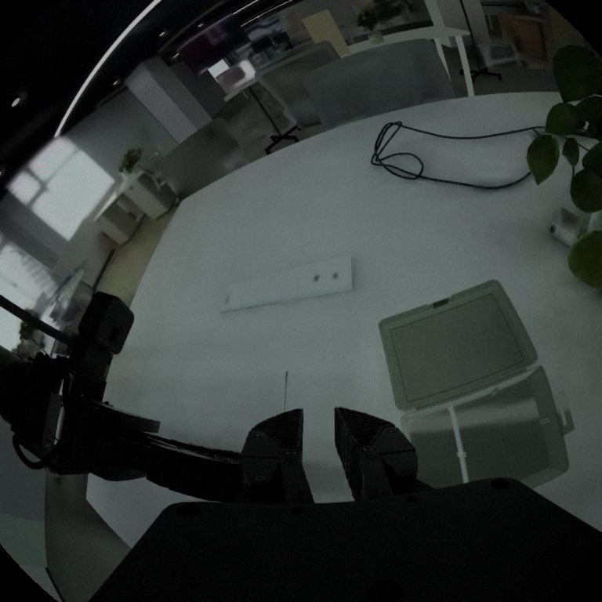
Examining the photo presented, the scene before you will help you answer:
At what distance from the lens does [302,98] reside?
1.209m

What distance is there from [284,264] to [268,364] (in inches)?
7.51

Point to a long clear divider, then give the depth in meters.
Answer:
[453,411], 0.209 meters

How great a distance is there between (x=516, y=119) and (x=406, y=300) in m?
0.594

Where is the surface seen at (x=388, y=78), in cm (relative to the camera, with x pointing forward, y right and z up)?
(62.5, 28.6, 72.7)

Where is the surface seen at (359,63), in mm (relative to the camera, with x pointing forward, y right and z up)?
(607, 190, 772)

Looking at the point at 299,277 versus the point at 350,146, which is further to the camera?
the point at 350,146

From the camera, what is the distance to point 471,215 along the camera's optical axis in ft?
1.151

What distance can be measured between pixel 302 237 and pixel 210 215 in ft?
1.355

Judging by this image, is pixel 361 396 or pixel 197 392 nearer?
pixel 361 396

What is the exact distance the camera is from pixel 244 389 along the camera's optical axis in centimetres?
39.5

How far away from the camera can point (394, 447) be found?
9.7 cm

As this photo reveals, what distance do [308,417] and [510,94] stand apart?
39.12 inches

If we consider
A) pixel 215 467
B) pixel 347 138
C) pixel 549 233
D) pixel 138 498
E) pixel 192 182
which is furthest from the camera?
pixel 192 182

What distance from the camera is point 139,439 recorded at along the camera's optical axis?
6.13 inches

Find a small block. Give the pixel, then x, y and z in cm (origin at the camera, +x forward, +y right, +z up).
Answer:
(568, 232), at (22.9, 37.5, 9.6)

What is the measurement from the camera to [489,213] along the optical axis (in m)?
0.336

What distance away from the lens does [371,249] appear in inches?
16.25

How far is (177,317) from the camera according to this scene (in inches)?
22.88
